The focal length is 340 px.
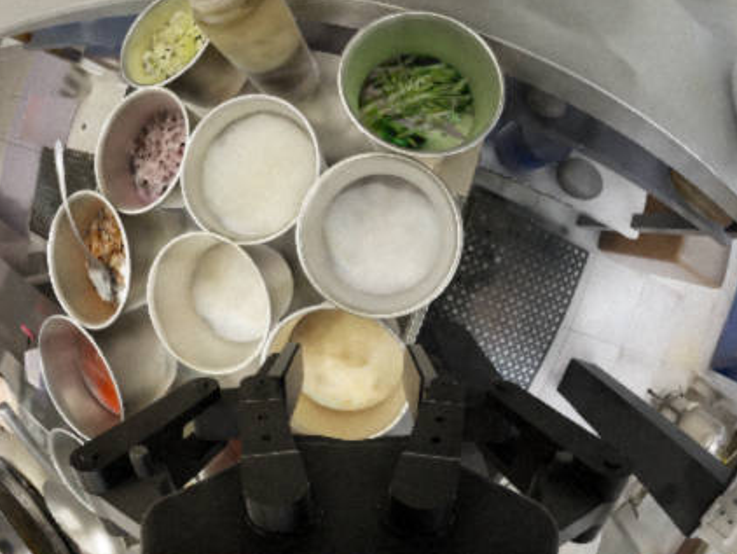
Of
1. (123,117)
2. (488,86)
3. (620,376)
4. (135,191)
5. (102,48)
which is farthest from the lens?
(620,376)

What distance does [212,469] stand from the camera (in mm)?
281

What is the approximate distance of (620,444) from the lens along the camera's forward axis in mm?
691

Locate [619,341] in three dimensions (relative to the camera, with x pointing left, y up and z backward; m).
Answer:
(-1.013, -0.273, -1.094)

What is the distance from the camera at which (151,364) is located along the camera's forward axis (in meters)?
0.331

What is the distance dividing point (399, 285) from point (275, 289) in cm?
10.6

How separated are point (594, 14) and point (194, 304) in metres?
0.500

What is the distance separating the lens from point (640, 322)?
42.42 inches

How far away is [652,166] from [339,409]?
22.91 inches

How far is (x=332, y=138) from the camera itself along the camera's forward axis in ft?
1.130

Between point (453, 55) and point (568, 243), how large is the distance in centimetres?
102.2

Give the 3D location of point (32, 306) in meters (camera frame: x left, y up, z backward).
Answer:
(1.108, -0.121, -0.721)

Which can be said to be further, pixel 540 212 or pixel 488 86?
pixel 540 212

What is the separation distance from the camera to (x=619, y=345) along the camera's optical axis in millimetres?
1096

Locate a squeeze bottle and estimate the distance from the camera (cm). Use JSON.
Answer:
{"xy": [243, 0], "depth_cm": 15.9}

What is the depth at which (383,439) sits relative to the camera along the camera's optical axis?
0.081 m

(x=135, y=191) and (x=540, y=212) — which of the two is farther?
(x=540, y=212)

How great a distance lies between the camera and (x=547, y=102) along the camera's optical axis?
36.9 centimetres
